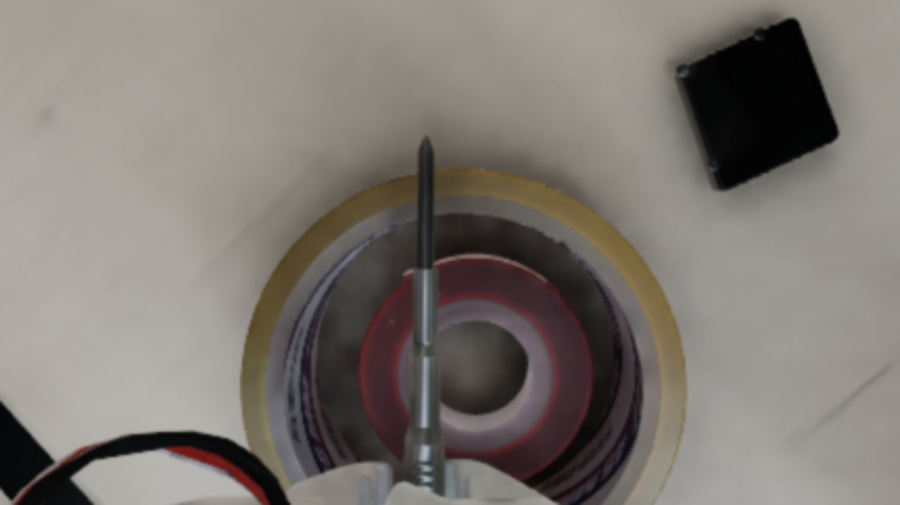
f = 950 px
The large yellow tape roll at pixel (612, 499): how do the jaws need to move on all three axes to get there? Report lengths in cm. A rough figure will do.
The move is 5 cm right, 1 cm down and 1 cm forward.
